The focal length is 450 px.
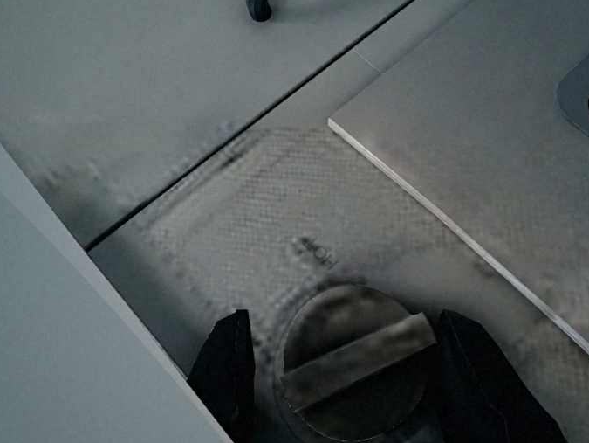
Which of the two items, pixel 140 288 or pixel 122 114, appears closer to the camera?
pixel 140 288

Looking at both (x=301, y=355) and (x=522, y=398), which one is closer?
(x=522, y=398)

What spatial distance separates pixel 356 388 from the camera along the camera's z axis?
0.400ft

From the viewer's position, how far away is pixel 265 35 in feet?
0.60

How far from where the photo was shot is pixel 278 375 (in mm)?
137

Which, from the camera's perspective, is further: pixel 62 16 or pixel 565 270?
pixel 62 16

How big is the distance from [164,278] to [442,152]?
104 millimetres

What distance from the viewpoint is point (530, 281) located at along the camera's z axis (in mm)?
139

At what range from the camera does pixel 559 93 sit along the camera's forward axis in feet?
0.53

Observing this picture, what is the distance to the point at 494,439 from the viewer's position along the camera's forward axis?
90 millimetres

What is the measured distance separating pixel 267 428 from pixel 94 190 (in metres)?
0.10

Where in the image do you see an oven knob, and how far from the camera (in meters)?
(347,373), 0.115 meters

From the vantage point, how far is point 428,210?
154 millimetres

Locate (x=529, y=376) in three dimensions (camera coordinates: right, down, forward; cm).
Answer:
(7.0, 4.6, 13.4)

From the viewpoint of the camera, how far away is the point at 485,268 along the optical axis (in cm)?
14.6

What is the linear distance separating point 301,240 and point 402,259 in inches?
1.34

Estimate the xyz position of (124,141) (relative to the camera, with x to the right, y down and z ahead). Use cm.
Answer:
(-6.3, -3.0, 16.9)

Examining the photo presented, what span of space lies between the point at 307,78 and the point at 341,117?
0.03m
